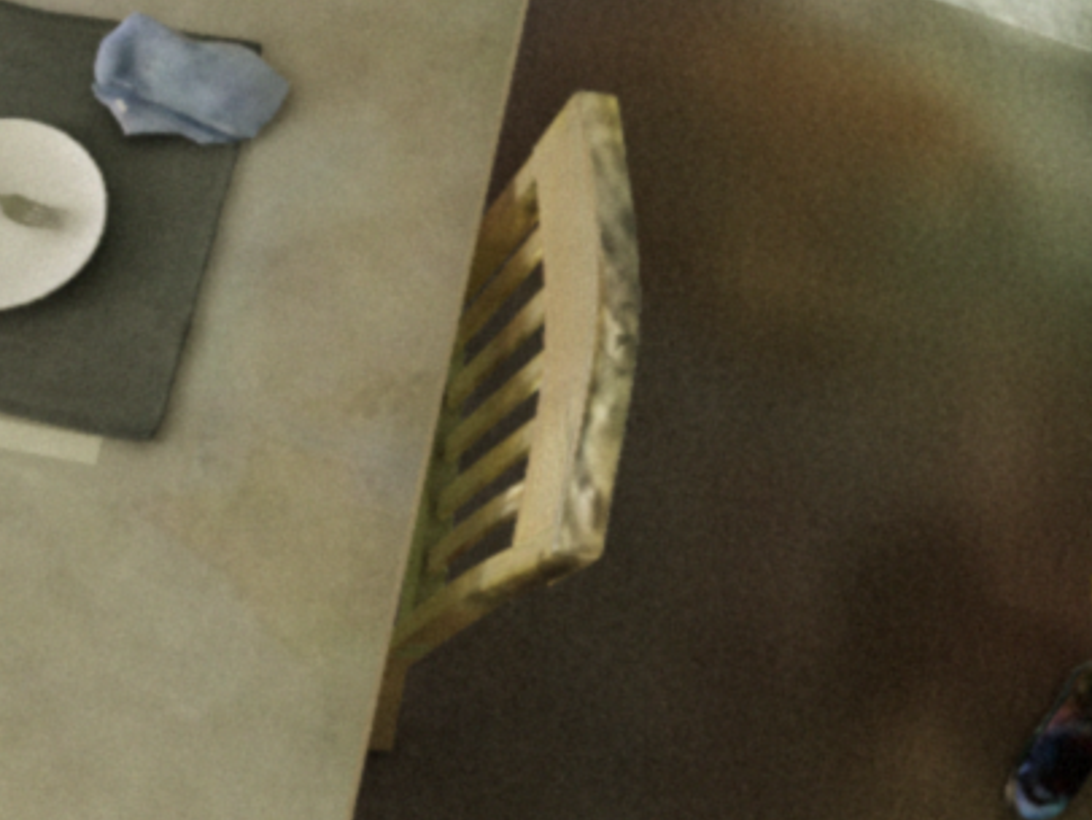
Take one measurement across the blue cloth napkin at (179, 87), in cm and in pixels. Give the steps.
Actual size ~ 17.1 cm
Edges: (97, 61), (272, 118)
Apparent size = sqrt((272 - 97)**2 + (118 - 61)**2) = 184 px
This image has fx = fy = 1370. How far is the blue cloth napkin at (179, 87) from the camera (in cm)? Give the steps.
Depth = focal length * actual size / apparent size = 1370 * 17.1 / 184 = 127.3 cm
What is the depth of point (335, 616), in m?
1.07
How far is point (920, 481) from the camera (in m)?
2.07
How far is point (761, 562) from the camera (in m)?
1.97
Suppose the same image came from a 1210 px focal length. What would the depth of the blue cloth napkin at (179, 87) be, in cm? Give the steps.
Depth = focal length * actual size / apparent size = 1210 * 17.1 / 184 = 112.5 cm
